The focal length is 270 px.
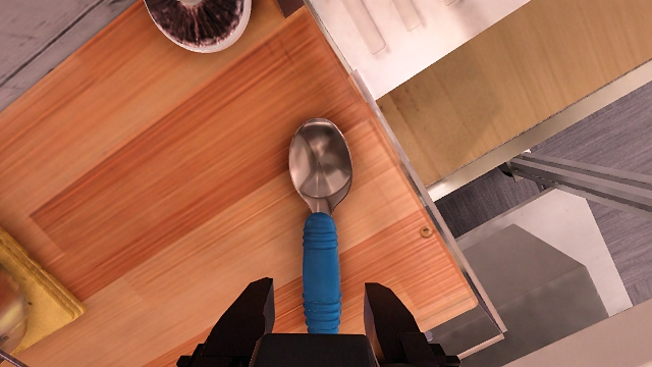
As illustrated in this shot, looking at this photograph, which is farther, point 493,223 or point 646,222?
point 646,222

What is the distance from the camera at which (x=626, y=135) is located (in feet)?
2.170

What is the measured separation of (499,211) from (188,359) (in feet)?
2.623

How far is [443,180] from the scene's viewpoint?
0.236 metres

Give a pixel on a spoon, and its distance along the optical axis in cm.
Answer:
(319,156), 15.0 cm

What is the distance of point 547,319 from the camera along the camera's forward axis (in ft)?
1.287

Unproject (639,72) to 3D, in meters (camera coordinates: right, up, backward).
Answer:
(0.245, 0.087, -0.213)

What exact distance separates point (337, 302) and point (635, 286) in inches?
42.31

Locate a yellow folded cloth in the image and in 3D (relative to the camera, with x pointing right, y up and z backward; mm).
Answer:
(37,281), at (-178, -60, -167)

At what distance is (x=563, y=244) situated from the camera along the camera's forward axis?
0.528 m

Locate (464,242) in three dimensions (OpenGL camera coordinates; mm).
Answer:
(270, -114, -530)

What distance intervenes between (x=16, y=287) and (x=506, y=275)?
1.791 ft

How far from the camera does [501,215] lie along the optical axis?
52.2 cm

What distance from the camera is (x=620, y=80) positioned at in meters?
0.214

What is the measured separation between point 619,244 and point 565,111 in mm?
818

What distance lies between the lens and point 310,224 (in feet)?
0.499

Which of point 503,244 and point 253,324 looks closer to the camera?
point 253,324

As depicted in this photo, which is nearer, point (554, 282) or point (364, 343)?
point (364, 343)

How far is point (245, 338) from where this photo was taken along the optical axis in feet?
0.310
